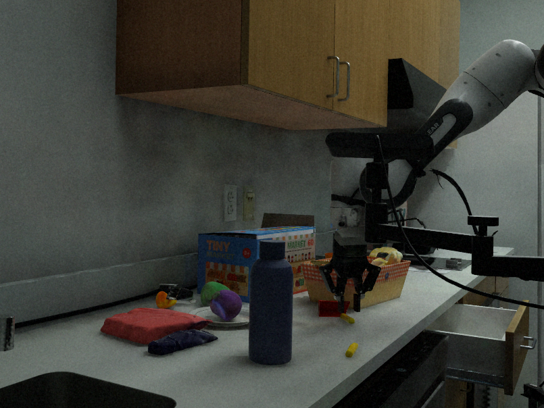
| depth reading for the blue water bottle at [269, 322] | 0.9 m |
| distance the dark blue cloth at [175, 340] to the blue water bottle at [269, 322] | 0.2 m |
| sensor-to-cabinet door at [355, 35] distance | 1.7 m |
